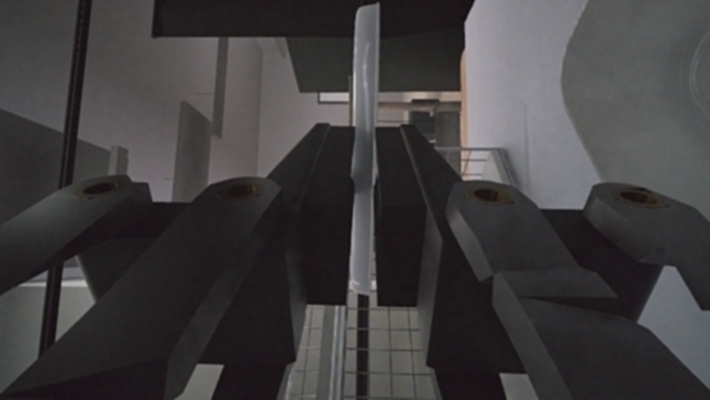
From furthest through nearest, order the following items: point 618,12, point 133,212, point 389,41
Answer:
point 389,41, point 618,12, point 133,212

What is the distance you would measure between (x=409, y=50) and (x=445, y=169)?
2007mm

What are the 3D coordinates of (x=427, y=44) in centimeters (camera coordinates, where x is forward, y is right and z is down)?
(184.2, 39.0, -83.1)

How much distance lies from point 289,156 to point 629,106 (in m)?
0.197

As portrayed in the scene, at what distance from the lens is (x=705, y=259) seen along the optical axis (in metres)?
0.036

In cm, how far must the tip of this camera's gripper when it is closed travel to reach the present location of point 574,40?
14.9

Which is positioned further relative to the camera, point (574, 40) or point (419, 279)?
point (574, 40)

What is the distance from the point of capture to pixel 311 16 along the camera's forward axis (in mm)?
1416

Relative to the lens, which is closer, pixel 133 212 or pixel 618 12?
pixel 133 212

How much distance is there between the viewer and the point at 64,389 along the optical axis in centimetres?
2.1

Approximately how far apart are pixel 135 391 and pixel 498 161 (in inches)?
16.58

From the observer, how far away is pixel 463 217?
41 millimetres

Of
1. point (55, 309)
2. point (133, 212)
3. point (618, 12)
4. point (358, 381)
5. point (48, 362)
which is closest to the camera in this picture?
point (48, 362)

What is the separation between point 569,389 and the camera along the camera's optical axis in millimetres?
21

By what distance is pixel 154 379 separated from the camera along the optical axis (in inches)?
0.90

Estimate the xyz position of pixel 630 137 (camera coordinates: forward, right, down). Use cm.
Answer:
(16.9, 13.6, -3.1)

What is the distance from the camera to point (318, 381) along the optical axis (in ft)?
0.818

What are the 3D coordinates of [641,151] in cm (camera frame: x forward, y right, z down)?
(16.4, 13.6, -2.3)

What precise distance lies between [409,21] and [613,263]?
156.2 cm

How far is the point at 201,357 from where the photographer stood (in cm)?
5.5

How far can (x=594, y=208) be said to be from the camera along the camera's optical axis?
0.047m

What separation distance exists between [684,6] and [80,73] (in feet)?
5.625

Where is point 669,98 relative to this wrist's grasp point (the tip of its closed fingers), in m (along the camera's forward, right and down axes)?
(0.075, 0.164, -0.042)

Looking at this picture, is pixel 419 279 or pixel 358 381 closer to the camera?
pixel 419 279

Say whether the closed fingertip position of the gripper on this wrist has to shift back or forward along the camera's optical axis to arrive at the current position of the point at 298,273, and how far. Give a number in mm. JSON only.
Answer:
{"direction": "back", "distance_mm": 51}

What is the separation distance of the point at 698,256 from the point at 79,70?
5.703ft

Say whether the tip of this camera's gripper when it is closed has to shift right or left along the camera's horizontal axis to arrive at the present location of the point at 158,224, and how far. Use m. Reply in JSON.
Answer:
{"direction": "left", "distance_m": 0.031}
